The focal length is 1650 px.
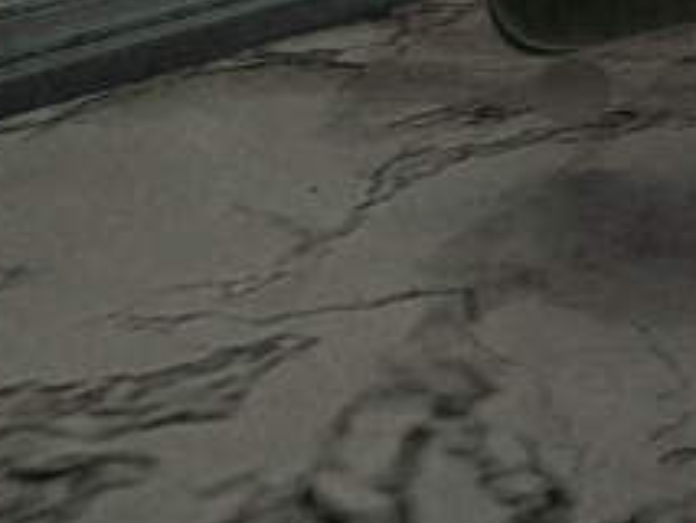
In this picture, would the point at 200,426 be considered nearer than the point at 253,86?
Yes

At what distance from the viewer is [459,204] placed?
32.9cm

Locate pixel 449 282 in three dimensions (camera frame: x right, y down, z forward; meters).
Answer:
(0.018, 0.004, 0.300)

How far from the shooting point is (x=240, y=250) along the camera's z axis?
0.314 m

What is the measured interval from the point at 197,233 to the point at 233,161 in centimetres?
3.3

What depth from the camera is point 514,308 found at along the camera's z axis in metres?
0.291

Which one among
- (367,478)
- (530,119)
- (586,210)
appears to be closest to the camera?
(367,478)

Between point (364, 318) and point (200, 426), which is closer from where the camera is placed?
point (200, 426)

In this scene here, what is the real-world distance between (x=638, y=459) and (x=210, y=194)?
120 mm

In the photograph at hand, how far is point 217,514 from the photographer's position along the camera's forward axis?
0.241m

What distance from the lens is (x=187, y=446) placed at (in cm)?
25.7

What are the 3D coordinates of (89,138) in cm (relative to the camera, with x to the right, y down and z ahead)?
(-5.5, -2.6, 36.1)

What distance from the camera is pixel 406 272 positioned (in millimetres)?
304

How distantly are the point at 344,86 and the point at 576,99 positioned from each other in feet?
0.239

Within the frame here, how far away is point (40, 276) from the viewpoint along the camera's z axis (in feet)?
1.006

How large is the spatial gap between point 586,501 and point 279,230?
102mm

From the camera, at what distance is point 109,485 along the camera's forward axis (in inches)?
9.78

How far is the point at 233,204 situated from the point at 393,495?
103mm

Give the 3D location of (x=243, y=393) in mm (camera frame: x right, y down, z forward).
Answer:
(-17, 21, 269)

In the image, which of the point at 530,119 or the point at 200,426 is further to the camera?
the point at 530,119

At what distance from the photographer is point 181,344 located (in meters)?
0.284

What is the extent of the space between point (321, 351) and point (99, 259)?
5.4 cm

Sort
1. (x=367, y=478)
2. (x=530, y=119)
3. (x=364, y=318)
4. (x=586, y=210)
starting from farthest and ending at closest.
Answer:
1. (x=530, y=119)
2. (x=586, y=210)
3. (x=364, y=318)
4. (x=367, y=478)
